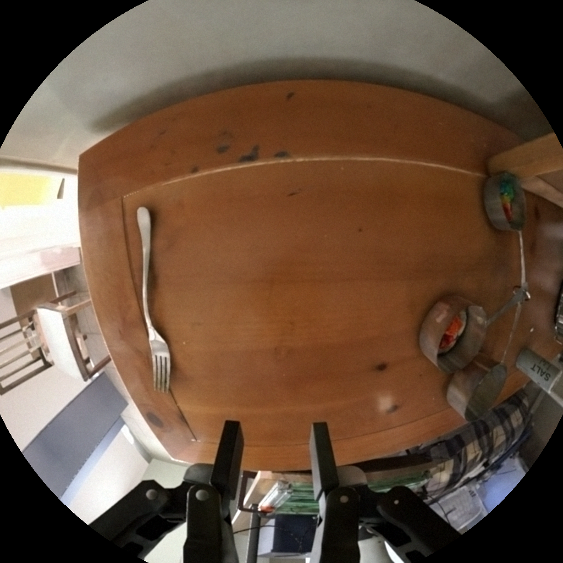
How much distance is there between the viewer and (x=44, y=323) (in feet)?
2.31

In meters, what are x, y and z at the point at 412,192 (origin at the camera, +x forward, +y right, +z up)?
(0.148, 0.112, 0.076)

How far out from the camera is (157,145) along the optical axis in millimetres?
143

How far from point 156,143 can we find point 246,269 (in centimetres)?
14.5

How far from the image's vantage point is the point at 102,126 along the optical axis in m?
0.15

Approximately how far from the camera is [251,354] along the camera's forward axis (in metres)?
0.18

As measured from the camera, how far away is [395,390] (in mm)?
194

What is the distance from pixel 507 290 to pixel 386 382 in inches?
8.04

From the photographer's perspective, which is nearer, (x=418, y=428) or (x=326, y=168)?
(x=326, y=168)

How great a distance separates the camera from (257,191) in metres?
0.15

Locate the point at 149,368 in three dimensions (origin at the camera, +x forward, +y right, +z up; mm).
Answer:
(195, -148, -97)

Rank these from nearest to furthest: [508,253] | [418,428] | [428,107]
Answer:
[428,107], [508,253], [418,428]

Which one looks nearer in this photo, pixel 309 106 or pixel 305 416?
pixel 309 106

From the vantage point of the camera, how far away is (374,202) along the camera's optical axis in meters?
0.15

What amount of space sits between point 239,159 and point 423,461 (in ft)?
3.00

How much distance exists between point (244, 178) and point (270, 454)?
1.058ft

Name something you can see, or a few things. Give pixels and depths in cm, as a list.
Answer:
- metal utensil (145,219): 15.3 cm
- small measuring cup (496,209): 12.6 cm

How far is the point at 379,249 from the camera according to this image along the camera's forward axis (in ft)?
0.53
